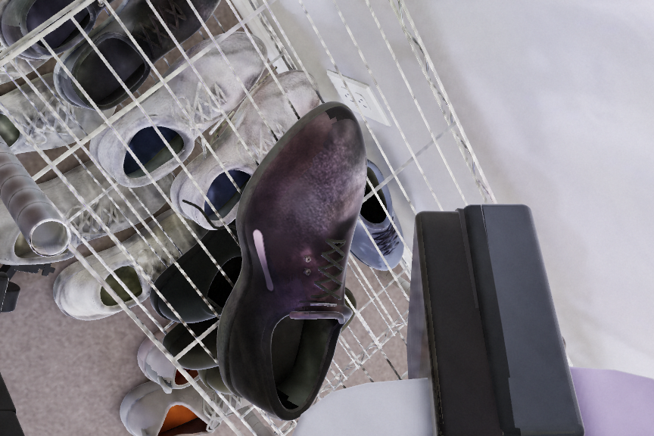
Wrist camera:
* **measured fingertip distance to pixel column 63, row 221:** 39 centimetres
